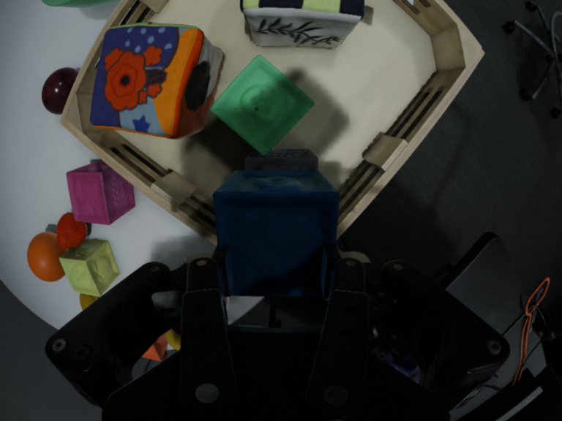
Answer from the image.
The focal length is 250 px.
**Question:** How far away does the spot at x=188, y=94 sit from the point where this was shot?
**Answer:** About 0.145 m.

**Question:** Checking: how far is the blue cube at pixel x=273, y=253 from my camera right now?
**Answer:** Roughly 0.111 m from the viewpoint.

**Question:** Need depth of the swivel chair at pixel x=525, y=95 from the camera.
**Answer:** Maybe 0.753 m.

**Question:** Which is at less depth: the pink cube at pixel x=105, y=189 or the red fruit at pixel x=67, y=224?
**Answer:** It looks like the pink cube is nearer.

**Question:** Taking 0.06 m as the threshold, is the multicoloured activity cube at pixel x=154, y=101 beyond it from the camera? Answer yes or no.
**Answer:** Yes.

